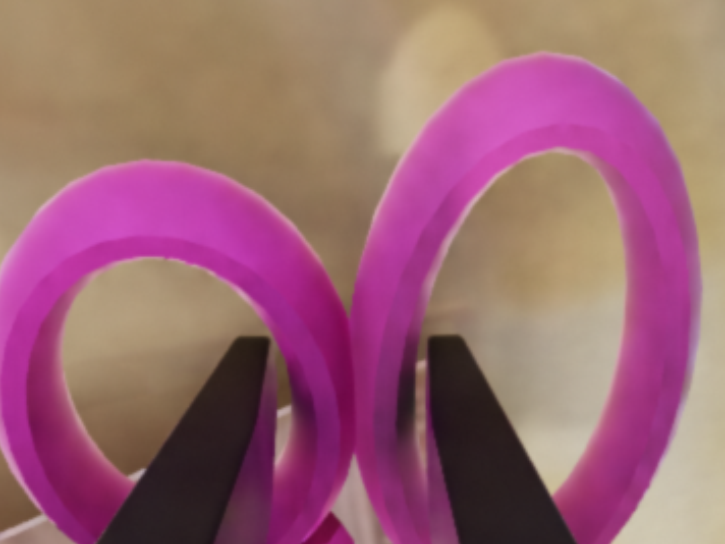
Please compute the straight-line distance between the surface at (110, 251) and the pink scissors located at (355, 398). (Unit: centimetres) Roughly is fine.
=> Looks like 3 centimeters.
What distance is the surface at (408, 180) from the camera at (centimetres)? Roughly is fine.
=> Approximately 10 centimeters.
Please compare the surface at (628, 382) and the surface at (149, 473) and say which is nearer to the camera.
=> The surface at (149, 473) is the nearer one.
